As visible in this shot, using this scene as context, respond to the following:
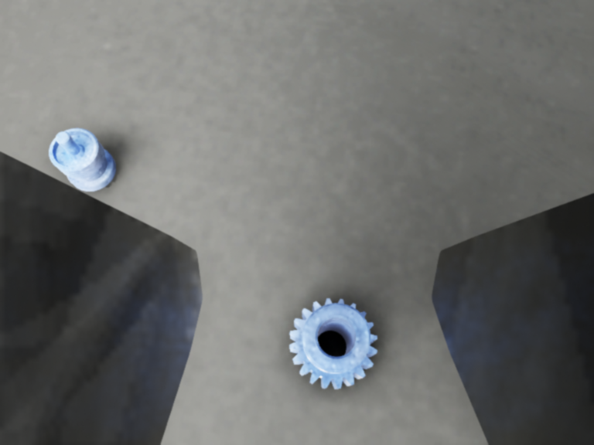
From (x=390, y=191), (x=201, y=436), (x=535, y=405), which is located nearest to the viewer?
(x=535, y=405)

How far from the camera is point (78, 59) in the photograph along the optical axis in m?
0.168

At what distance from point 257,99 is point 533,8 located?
0.102 m

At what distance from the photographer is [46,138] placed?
15.8cm

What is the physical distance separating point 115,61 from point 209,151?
1.85 inches

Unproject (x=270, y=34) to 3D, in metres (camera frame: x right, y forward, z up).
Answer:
(-0.009, 0.172, 0.064)

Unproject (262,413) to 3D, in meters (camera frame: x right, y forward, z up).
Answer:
(-0.009, 0.131, -0.050)

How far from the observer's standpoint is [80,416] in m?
0.047

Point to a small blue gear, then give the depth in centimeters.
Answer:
[314,354], 11.6 centimeters

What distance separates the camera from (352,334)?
0.123 metres

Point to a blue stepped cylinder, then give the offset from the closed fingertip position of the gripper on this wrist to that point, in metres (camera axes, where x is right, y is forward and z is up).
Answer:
(89, 157), offset (-0.062, 0.045, 0.027)

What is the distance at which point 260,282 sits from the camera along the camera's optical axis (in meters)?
0.143

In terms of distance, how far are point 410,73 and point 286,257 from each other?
2.95 inches

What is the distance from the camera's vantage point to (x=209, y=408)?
13.1 centimetres

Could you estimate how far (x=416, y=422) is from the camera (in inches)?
5.13

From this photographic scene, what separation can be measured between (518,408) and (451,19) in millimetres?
147

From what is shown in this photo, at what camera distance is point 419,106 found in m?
0.162

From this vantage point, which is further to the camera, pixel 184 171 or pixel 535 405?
pixel 184 171
